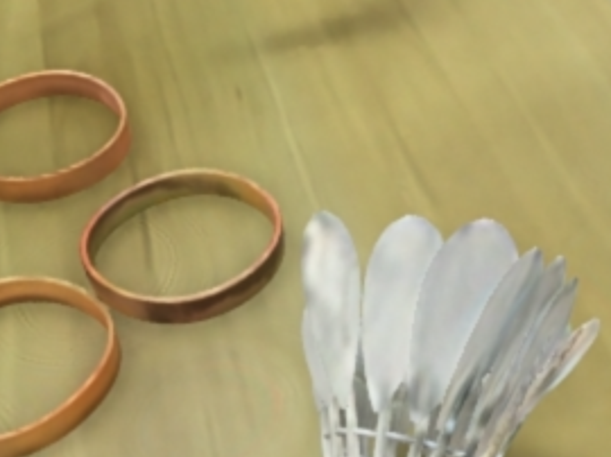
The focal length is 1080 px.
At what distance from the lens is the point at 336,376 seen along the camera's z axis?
0.698 ft

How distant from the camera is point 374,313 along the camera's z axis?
0.208m

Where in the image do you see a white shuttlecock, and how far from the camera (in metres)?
(471, 313), 0.205 metres

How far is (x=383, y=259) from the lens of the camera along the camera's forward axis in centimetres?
20.8

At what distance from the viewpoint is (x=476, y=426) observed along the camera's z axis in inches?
8.16

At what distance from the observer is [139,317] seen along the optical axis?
35.2 cm

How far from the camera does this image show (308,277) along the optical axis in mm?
221

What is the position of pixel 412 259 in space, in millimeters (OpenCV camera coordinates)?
(21, 6, 207)

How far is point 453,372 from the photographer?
205mm

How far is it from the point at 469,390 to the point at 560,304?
2.6cm

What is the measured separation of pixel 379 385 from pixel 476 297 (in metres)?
0.025

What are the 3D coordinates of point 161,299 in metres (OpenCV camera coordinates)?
(-0.045, 0.023, 0.343)

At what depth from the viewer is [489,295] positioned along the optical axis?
0.674 feet
